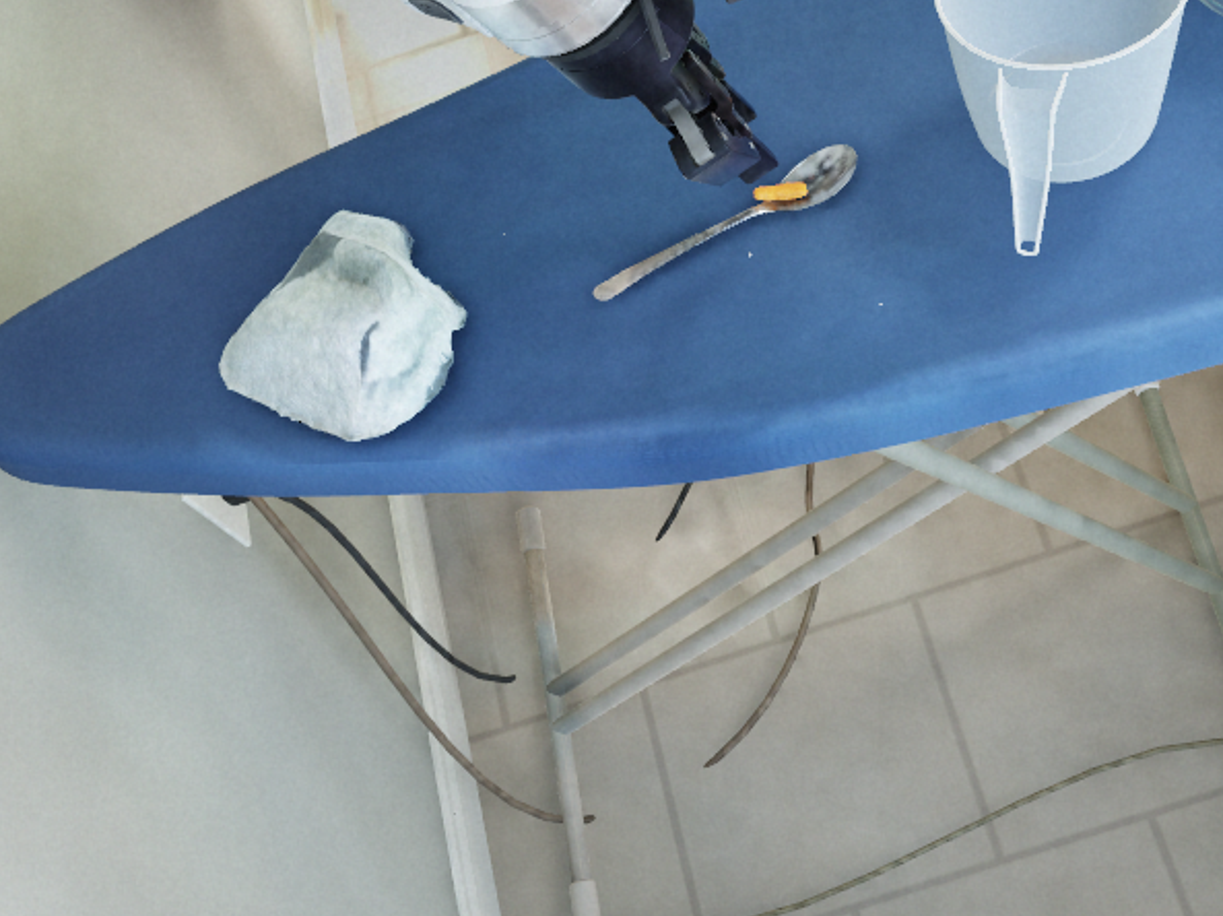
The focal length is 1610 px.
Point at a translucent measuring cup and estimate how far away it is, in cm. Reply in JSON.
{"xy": [1085, 67], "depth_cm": 81.6}
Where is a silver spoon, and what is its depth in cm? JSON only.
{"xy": [823, 172], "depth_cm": 95.4}
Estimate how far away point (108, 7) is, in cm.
147.0
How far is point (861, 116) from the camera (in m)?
0.973
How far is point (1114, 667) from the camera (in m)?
1.713
